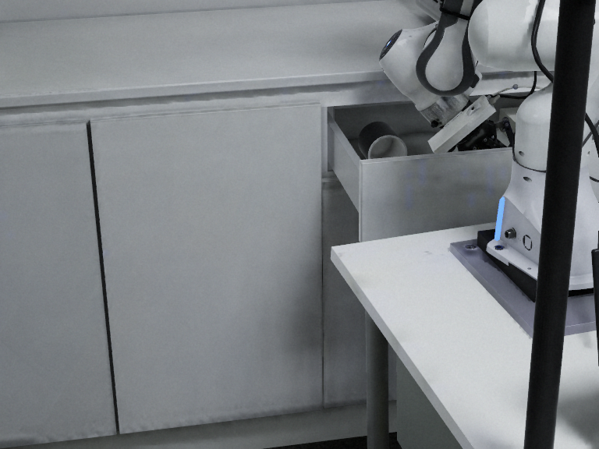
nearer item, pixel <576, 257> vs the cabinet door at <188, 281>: pixel <576, 257>
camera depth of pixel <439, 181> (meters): 1.9
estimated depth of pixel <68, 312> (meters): 2.3
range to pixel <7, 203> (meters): 2.1
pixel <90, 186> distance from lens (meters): 2.2
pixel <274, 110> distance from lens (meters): 2.2
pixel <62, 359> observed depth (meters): 2.3
